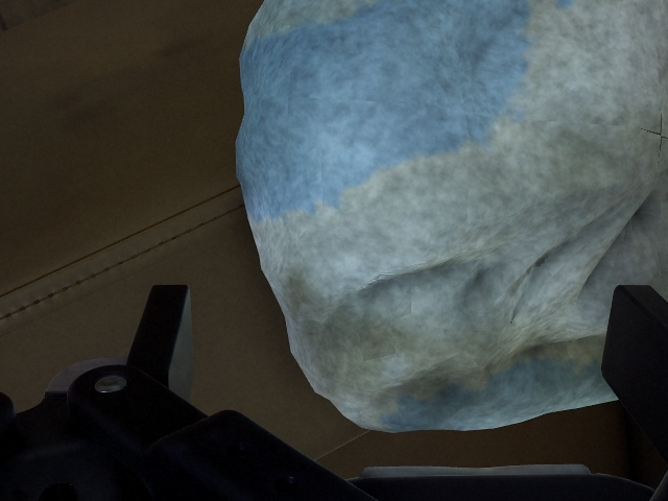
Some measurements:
camera to the spot at 172,263 distance pls
Use inches.
=> 8.9 inches
How much distance lies between the spot at 179,211 and the spot at 422,8, point to point? Use inches.
=> 3.8 inches
What's the camera's distance to the spot at 375,13? Use inches.
=> 6.8 inches
So how far is the spot at 451,347 from the spot at 218,257? Use inches.
=> 3.0 inches
Please give distance of the spot at 375,13 from the spot at 172,263. Use inches.
=> 3.7 inches
Checking: how far is the spot at 179,211 from my camera right now? Use inches.
=> 9.1 inches
